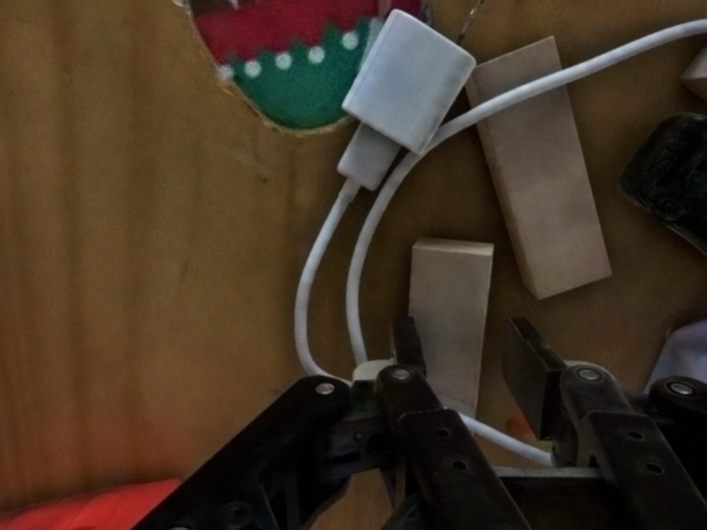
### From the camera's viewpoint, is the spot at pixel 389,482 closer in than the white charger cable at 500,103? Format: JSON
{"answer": true}

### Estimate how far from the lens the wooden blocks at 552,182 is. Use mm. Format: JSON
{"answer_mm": 151}

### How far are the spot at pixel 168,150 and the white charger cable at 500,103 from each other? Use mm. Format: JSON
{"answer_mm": 104}

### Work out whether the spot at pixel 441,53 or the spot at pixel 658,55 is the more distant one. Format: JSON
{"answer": "spot at pixel 658,55"}

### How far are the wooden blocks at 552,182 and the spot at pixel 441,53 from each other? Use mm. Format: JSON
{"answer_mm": 53}

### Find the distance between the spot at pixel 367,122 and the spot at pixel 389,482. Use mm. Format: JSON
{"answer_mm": 91}

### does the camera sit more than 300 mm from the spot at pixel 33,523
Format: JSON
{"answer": false}

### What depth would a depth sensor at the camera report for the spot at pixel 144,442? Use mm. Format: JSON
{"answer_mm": 196}

